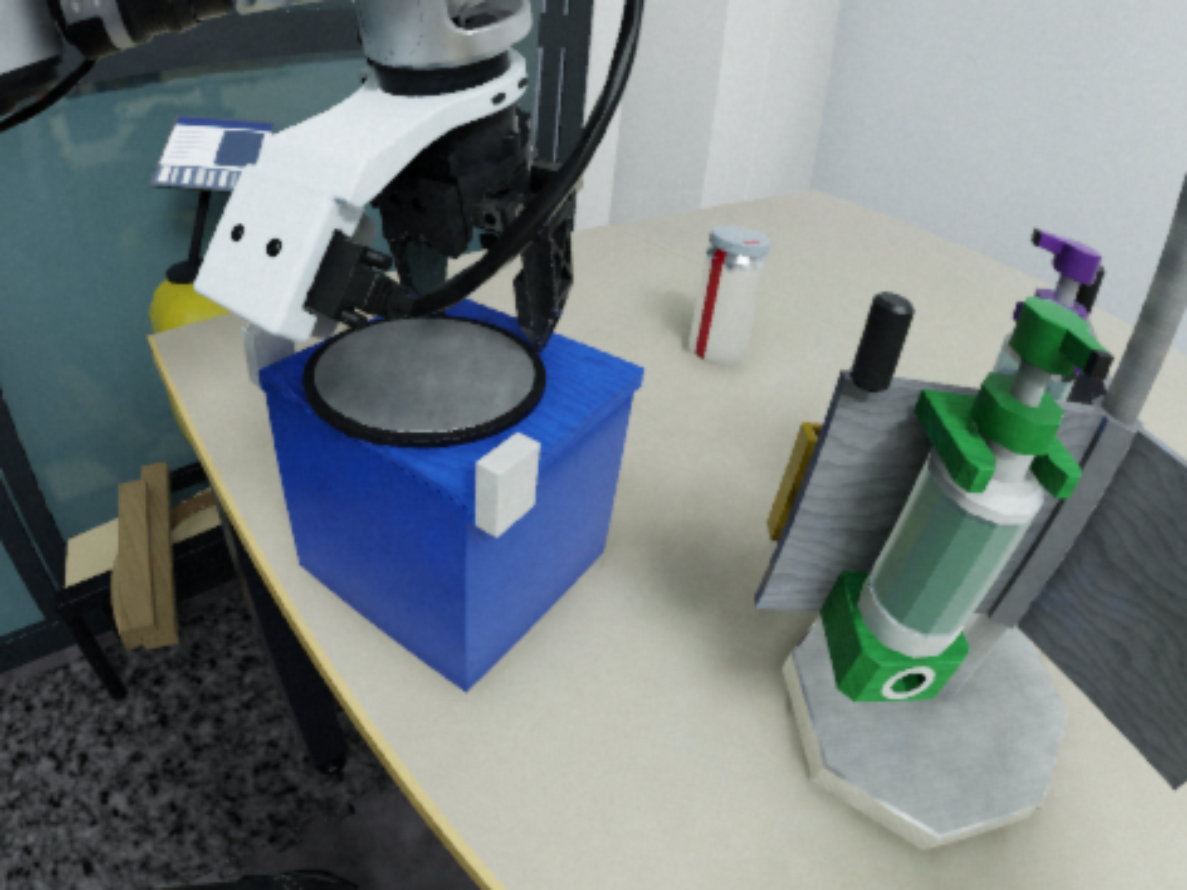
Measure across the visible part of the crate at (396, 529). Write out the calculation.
Physical span ≈ 16.3 cm
Opposite edges: (287, 507), (610, 515)
Span in pixels = √((610 - 287)² + (515 - 507)²) = 323 px
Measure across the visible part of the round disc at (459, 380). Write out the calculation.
Physical span ≈ 10.1 cm
Opposite edges: (302, 380), (545, 380)
Span in pixels = 545 - 302 = 243 px
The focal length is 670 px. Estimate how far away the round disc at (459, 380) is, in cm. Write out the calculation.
Distance from the camera = focal length · physical span / span in pixels = 670 · 10.1 / 243 = 27.8 cm
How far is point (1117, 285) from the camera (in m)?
1.044
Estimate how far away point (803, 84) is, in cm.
138.4
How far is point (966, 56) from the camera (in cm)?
116.6
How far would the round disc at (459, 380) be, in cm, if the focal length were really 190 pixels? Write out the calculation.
Distance from the camera = focal length · physical span / span in pixels = 190 · 10.1 / 243 = 7.9 cm
